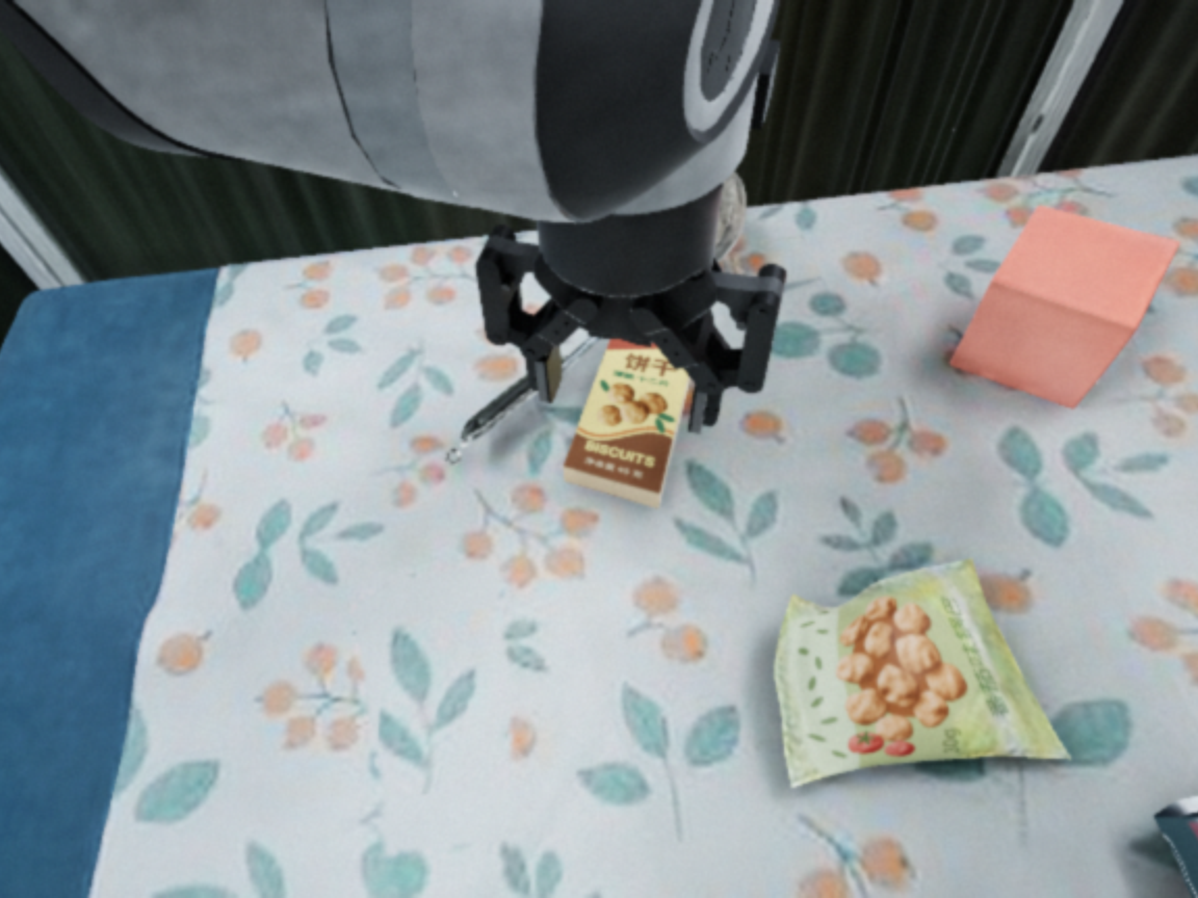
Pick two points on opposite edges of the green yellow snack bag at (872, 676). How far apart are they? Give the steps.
Real size ≈ 11.2 cm
Opposite edges: (776, 690), (1014, 658)
Size in the image = √((1014 − 776)² + (690 − 658)²) = 240 px
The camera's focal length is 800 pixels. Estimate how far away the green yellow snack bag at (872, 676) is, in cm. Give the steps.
Distance from the camera = focal length × real size ÷ size in the image = 800 × 11.2 ÷ 240 = 37.3 cm
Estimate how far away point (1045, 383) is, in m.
0.46
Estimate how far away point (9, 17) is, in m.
0.18
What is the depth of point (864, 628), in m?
0.37
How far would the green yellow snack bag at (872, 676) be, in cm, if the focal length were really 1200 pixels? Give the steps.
Distance from the camera = focal length × real size ÷ size in the image = 1200 × 11.2 ÷ 240 = 56.0 cm
